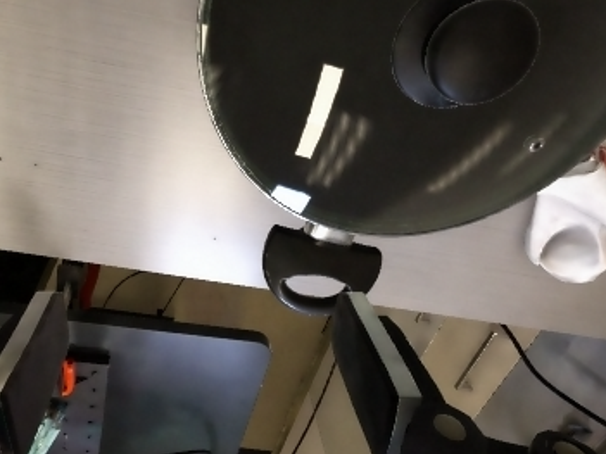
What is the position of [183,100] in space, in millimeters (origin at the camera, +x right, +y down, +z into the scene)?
(-99, -103, 321)

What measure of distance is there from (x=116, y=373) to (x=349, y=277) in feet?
0.880

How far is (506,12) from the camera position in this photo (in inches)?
7.41

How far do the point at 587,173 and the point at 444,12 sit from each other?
0.211 metres

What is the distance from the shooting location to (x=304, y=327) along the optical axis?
5.936ft

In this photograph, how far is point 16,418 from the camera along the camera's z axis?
8.5cm

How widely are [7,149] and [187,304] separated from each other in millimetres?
1386

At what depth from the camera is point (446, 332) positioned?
1.146 m

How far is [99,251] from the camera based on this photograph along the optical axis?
37.9 centimetres

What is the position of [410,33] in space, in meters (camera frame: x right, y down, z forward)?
(0.045, -0.091, 0.206)

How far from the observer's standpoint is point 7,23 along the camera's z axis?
0.837ft

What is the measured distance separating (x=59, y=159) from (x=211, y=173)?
0.435ft

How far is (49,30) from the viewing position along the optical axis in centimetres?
26.6

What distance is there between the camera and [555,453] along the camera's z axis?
95 mm
